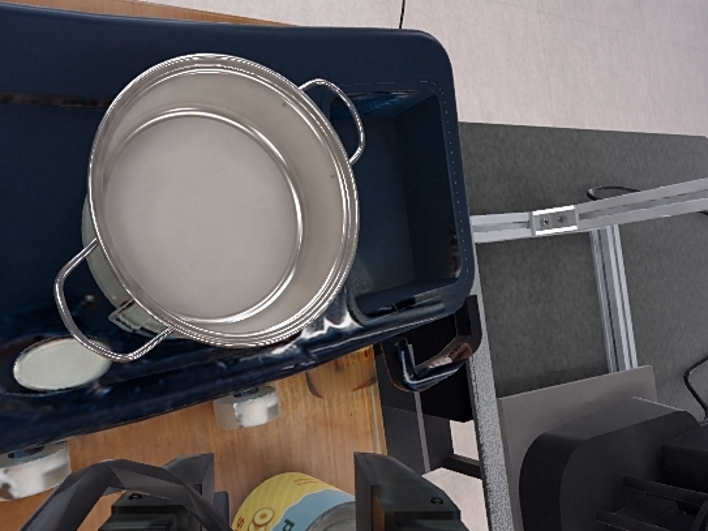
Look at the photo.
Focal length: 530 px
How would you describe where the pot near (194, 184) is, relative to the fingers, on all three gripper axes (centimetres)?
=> The pot is 3.4 centimetres left, 9.7 centimetres up and 4.9 centimetres forward.
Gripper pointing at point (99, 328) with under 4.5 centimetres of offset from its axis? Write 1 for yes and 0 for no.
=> 0
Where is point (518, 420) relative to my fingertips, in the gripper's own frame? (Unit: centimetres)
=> The TCP reaches point (518, 420) after a tool-frame translation of 17.6 centimetres right, 4.2 centimetres down and 24.0 centimetres forward.
